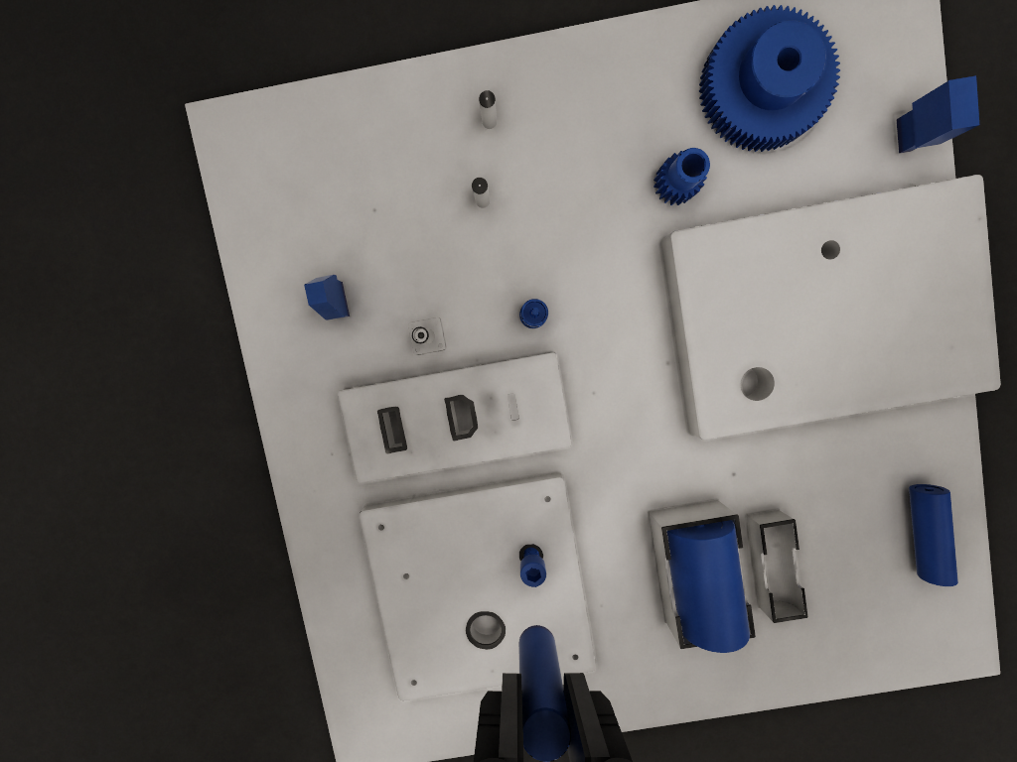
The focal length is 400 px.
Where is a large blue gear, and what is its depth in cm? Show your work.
Pixel: (755, 89)
Endpoints: (719, 38), (819, 118)
Size in the image = √((819 − 719)² + (118 − 38)²) = 128 px
Real size ≈ 6.2 cm
Distance = focal length × real size / size in the image = 400 × 6.2 / 128 = 19.4 cm
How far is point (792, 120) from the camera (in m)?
0.19
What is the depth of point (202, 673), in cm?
23.8
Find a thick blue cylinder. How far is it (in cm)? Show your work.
Pixel: (706, 561)
Endpoints: (699, 524), (717, 652)
Size in the image = √((717 − 699)² + (652 − 524)²) = 129 px
Real size ≈ 6.0 cm
Distance = focal length × real size / size in the image = 400 × 6.0 / 129 = 18.6 cm
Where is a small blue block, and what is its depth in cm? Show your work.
Pixel: (324, 301)
Endpoints: (321, 277), (331, 319)
Size in the image = √((331 − 321)² + (319 − 277)²) = 43 px
Real size ≈ 2.1 cm
Distance = focal length × real size / size in the image = 400 × 2.1 / 43 = 19.5 cm
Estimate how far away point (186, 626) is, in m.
0.24
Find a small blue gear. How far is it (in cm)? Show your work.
Pixel: (674, 184)
Endpoints: (665, 161), (700, 189)
Size in the image = √((700 − 665)² + (189 − 161)²) = 45 px
Real size ≈ 2.2 cm
Distance = focal length × real size / size in the image = 400 × 2.2 / 45 = 19.6 cm
